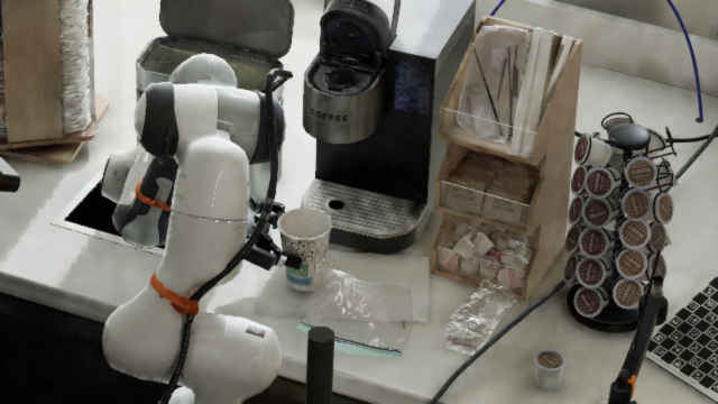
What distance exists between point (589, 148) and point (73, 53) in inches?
37.67

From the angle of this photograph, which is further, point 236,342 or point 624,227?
point 624,227

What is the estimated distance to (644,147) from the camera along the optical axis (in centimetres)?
441.5

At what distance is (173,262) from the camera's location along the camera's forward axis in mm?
4019

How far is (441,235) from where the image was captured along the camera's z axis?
4.665 metres

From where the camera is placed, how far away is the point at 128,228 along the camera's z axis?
442.4cm

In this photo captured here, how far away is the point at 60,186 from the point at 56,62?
21.2 cm

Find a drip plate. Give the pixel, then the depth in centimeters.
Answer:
(373, 221), 473.5 centimeters

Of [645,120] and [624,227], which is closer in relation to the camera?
[624,227]

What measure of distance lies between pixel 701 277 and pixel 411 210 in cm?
49.3

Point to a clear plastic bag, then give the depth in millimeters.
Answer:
(385, 312), 4511 millimeters

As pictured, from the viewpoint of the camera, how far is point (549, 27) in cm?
522.0

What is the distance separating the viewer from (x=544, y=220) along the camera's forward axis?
4608 millimetres

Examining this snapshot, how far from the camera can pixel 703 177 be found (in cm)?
493.9

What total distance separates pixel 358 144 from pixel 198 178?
0.795 m

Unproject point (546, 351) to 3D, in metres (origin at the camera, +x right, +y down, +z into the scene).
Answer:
(0.292, 0.233, 4.451)

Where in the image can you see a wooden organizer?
(553, 203)

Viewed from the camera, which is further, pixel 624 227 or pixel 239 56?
pixel 239 56

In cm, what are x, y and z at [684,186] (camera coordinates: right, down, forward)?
(56.0, -2.6, 491.5)

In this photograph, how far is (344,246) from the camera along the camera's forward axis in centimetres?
473.4
